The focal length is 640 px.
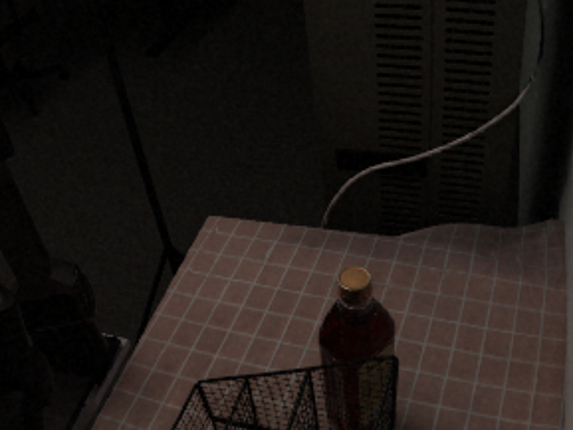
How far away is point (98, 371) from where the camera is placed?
0.84 meters

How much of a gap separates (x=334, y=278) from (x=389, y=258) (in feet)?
0.31

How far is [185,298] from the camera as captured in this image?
0.97 m

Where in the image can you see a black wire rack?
(316, 427)

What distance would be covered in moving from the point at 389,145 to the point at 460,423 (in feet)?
1.64

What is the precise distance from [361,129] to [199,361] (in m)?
0.47

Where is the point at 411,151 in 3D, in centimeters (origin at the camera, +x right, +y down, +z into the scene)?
(20.9, -10.7, 105.6)

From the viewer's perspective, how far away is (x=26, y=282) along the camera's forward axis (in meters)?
0.72

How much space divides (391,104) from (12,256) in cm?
62.2

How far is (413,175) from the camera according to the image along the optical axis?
108.3cm

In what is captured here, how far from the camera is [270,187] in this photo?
2369 mm

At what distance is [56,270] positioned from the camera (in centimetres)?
74.0

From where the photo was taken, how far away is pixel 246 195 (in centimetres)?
234.9

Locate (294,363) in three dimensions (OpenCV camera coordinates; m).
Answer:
(0.011, 0.202, 0.853)

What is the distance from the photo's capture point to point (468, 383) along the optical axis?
0.80 m

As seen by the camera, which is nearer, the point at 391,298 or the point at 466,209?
the point at 391,298

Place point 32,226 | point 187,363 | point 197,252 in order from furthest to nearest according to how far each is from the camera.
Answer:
point 197,252, point 187,363, point 32,226
